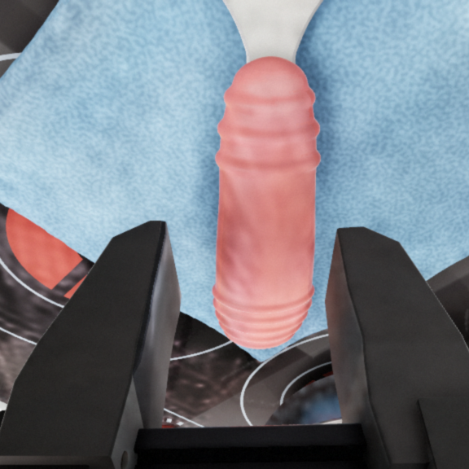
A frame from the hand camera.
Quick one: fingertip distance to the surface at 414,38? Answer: 53 mm
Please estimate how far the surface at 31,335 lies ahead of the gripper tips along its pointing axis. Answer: 27 mm
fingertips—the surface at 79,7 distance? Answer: 58 mm
